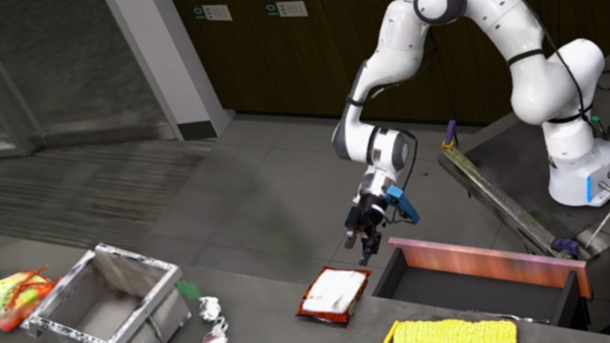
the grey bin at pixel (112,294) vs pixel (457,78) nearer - The grey bin at pixel (112,294).
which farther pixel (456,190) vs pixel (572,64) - Pixel (456,190).
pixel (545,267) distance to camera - 2.2 metres.
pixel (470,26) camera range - 3.6 metres.
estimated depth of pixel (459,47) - 3.7 metres.
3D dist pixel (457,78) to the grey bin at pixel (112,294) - 1.8 metres.
